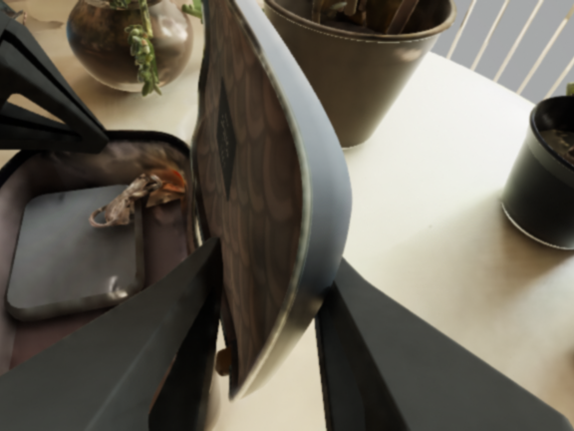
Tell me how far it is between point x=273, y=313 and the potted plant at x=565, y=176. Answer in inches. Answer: 9.1
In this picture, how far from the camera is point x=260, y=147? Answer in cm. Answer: 10.2
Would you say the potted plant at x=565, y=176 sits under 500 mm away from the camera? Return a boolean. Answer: true
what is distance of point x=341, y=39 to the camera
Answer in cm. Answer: 23.6
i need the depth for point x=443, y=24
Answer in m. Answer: 0.250
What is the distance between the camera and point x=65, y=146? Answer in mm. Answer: 241
